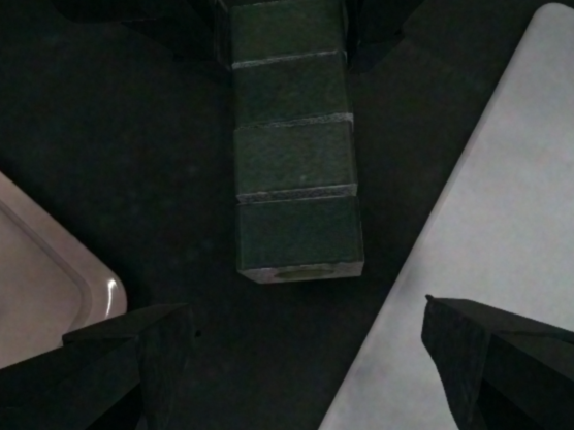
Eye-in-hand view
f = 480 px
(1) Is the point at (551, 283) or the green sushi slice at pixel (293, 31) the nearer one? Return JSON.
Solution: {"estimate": "green sushi slice at pixel (293, 31)"}
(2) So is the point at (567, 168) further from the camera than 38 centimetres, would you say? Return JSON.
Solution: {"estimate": false}
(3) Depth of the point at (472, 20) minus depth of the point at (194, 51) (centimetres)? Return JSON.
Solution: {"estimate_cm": 7.5}
